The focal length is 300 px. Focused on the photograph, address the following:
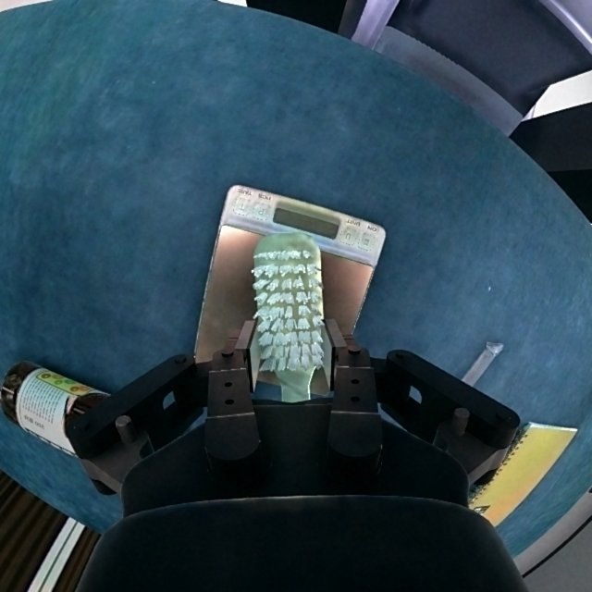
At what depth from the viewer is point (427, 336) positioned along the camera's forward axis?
8.44 inches

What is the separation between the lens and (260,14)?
0.147m

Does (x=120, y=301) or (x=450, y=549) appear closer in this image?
(x=450, y=549)

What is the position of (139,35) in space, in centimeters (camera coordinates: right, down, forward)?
(-12.3, -20.5, 14.6)

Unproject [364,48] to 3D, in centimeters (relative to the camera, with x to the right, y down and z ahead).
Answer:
(4.9, -17.7, 15.7)

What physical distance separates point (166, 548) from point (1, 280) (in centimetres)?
33.9

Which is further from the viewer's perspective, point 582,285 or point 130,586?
point 582,285

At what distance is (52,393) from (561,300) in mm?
470

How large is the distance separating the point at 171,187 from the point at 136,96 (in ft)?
0.267

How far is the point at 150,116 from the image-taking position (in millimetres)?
167

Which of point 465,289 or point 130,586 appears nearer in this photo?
point 130,586

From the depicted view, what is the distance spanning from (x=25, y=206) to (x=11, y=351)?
6.45 inches

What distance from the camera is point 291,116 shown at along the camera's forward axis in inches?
6.74

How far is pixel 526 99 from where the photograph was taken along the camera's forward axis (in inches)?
10.78

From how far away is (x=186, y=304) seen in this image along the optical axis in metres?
0.205

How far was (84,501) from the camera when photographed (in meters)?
0.284

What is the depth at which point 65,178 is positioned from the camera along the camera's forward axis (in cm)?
17.6
